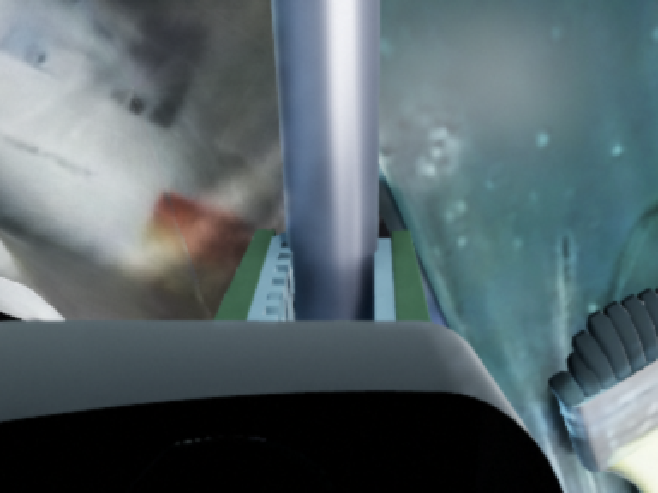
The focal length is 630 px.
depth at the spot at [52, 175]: 0.625m.
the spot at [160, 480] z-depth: 0.031m.
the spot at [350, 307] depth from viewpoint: 0.107m.
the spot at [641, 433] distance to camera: 0.228m.
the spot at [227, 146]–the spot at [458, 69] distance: 0.500m.
